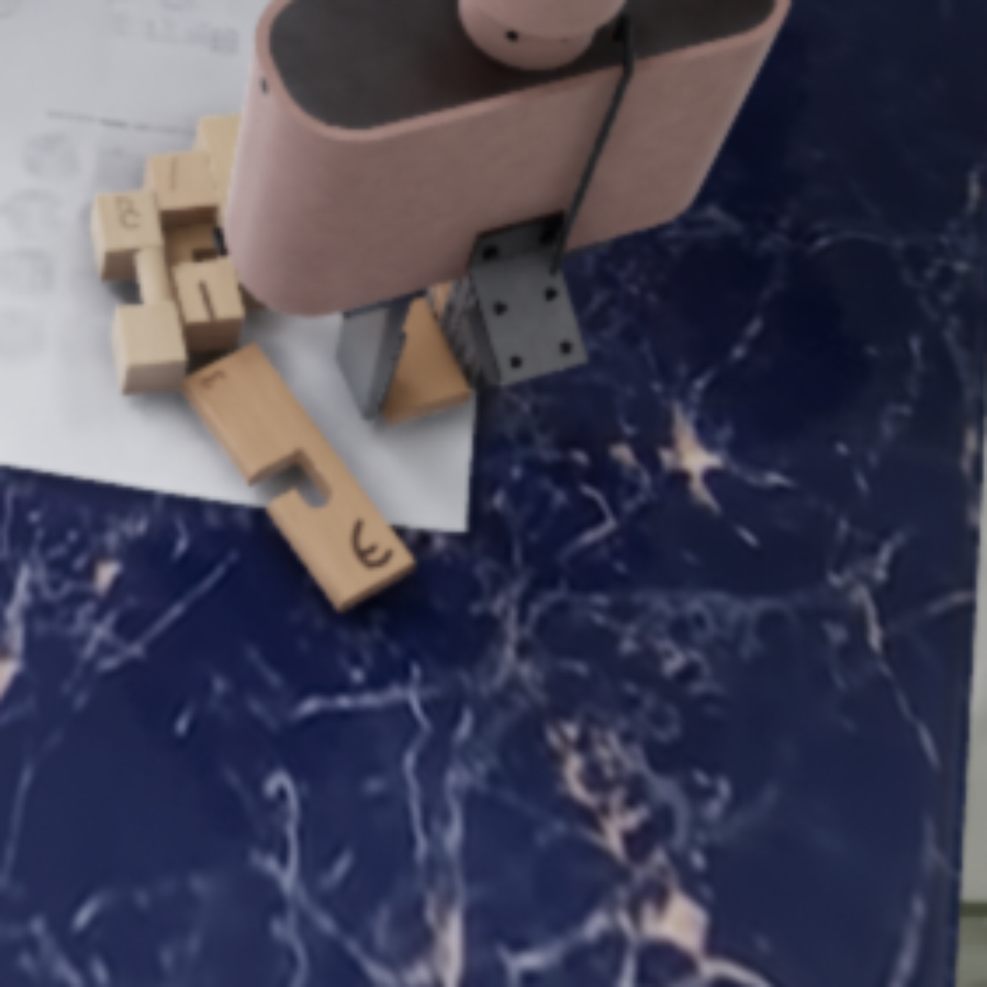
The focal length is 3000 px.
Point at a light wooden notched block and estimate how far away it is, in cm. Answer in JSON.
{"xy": [365, 565], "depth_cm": 92.3}
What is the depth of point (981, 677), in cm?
116.4
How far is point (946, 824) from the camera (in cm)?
91.2
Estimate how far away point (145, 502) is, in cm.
93.9
